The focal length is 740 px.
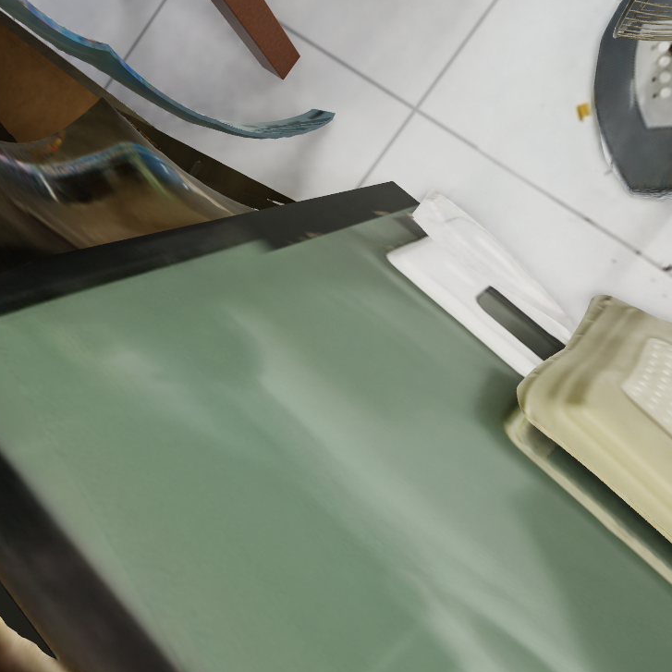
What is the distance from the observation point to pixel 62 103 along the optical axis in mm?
699

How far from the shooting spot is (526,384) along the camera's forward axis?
600 millimetres

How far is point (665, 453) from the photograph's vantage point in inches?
23.67

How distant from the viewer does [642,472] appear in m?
0.582

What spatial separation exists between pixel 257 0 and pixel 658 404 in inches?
23.22

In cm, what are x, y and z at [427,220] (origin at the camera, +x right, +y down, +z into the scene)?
(10.4, -13.7, 87.6)

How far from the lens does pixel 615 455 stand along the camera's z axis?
0.582 m

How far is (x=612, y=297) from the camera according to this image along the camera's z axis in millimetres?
862

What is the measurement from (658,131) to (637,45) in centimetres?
10.2

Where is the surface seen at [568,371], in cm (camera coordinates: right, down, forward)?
(18.8, 2.7, 63.9)

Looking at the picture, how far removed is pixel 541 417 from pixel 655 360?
19.9cm

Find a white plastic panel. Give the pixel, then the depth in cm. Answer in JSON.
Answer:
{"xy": [435, 211], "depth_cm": 89.5}

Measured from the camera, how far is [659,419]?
0.628 m

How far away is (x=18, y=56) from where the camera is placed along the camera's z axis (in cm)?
71.5
